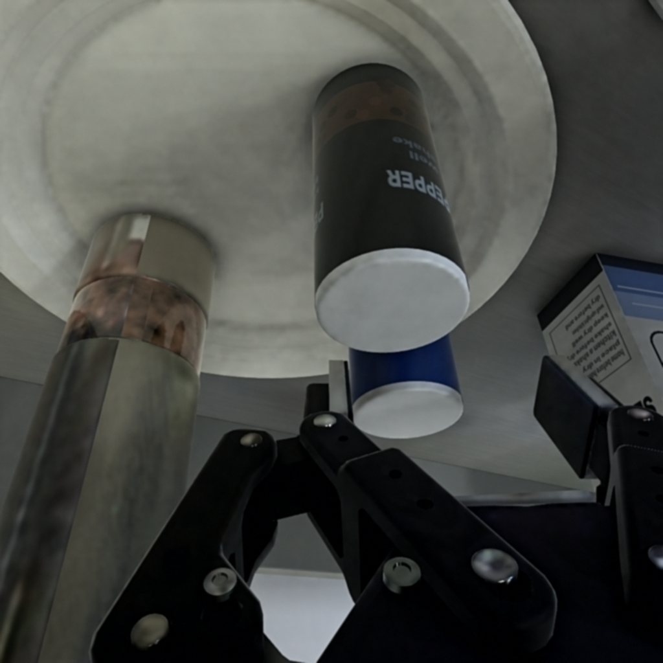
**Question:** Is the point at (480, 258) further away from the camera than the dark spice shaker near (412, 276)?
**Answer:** Yes.

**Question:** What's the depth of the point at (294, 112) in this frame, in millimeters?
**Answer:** Approximately 179 mm.

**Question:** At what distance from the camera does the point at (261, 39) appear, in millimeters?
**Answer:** Approximately 158 mm.

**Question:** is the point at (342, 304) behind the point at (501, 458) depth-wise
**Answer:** No.

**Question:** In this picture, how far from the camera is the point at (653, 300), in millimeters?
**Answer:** Approximately 235 mm.

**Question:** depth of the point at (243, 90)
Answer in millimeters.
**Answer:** Approximately 172 mm.

